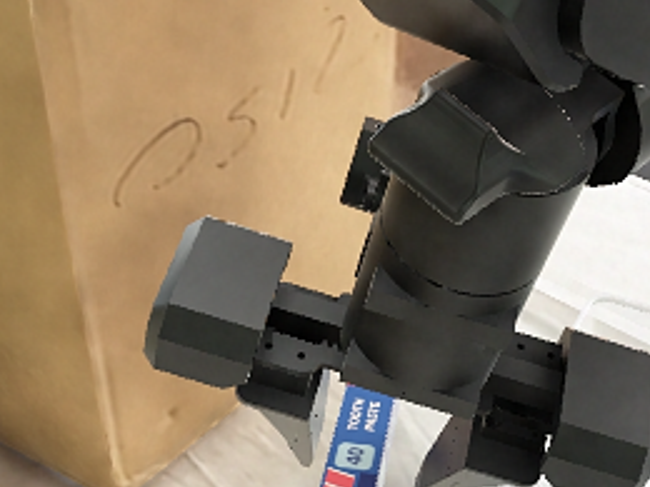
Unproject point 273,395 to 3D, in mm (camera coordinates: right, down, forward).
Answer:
(-18, 55, 453)

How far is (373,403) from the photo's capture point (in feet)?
1.865

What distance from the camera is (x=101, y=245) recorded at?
0.482m

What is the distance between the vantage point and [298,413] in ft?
1.477

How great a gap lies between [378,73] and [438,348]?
0.719 ft

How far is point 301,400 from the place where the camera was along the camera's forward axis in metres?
0.454

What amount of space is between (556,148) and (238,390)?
15.9 centimetres

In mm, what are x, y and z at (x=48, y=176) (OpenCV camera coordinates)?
(-98, -24, 454)

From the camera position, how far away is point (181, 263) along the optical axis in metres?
0.447

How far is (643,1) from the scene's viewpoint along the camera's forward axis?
33.5 centimetres

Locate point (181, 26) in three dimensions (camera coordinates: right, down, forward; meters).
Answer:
(-0.053, -0.080, 0.472)

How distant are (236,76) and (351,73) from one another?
0.083 meters

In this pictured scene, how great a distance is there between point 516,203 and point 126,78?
17.0cm

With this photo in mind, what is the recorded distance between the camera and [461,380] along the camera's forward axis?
424 millimetres

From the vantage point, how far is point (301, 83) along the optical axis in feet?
1.792

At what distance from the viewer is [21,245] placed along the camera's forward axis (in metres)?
0.487

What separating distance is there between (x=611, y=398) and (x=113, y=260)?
0.647 ft

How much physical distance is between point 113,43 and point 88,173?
1.91 inches
